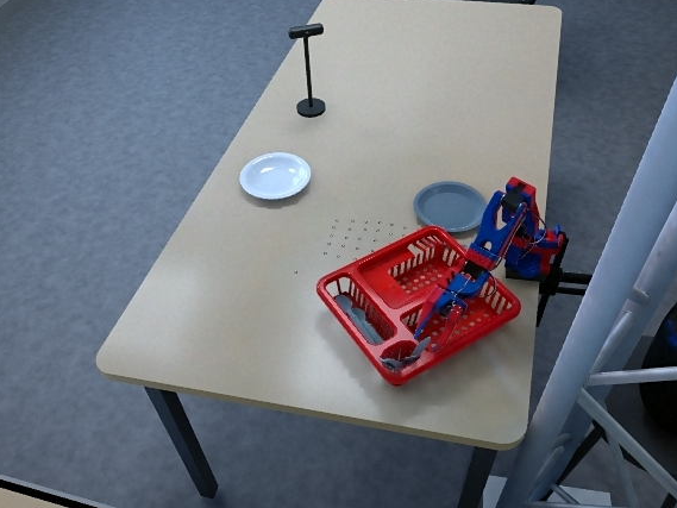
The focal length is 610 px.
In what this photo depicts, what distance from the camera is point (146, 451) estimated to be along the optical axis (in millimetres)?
1819

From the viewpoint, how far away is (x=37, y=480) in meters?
1.77

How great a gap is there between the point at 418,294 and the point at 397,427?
25.9cm

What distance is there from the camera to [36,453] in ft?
5.99

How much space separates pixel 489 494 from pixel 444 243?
0.80m

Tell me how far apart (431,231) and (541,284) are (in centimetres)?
30.1

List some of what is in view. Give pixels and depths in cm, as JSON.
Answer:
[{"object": "grey plate", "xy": [432, 204], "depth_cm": 142.0}, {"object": "white plate", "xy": [281, 169], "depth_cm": 152.0}, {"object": "red dish rack", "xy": [387, 306], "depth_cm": 114.1}]

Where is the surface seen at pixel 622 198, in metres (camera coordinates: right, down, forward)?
(1.149, -0.226, 2.488)

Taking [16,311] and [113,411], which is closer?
[113,411]

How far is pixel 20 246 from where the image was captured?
241.8 cm

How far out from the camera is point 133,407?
1920 mm

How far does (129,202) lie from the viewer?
2.57 meters

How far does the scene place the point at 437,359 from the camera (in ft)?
3.48

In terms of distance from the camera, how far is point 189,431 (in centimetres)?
146.7

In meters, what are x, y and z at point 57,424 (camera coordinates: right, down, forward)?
(-0.867, 0.526, 1.890)

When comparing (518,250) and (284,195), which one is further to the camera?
(284,195)

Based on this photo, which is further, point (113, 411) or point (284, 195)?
point (113, 411)

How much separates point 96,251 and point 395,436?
1360 millimetres
